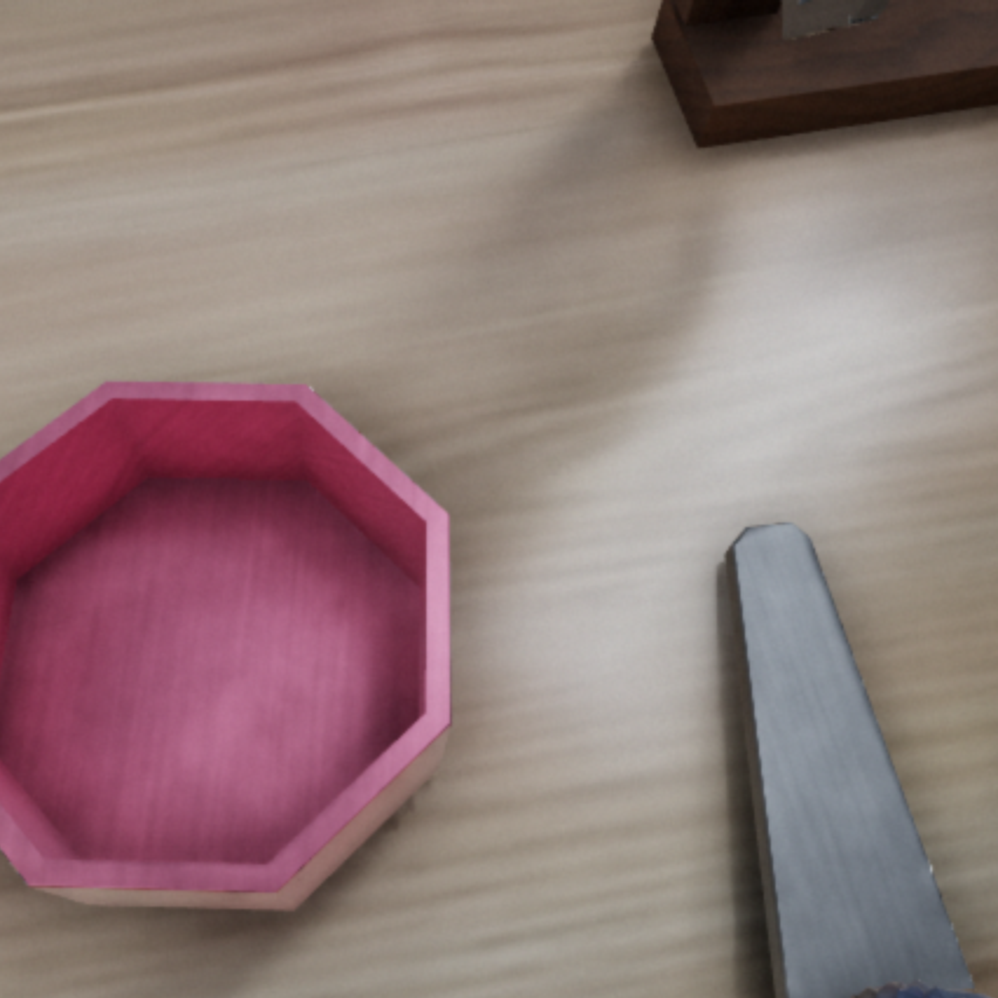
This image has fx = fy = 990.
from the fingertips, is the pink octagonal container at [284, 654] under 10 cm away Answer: yes
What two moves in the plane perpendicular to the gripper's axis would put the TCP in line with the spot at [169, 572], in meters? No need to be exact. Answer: Shift 0.03 m to the left and 0.01 m up.
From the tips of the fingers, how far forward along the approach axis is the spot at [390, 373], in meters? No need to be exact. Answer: Around 0.10 m to go.
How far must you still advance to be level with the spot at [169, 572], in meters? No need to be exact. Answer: Estimated 0.07 m.
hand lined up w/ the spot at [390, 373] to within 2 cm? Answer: no
